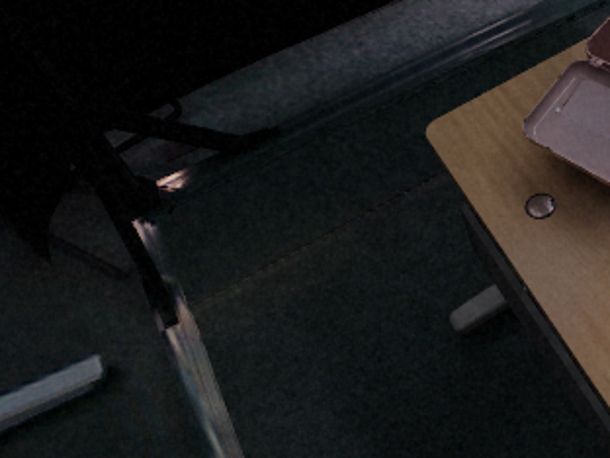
In this photo, of pixel (505,151) and pixel (460,308), the more distant one is pixel (460,308).
The segment joining pixel (460,308) and pixel (499,143) has a length of 0.57 m.
Measured in 3D, the distance from pixel (505,151) to pixel (567,310) is 0.31 m.
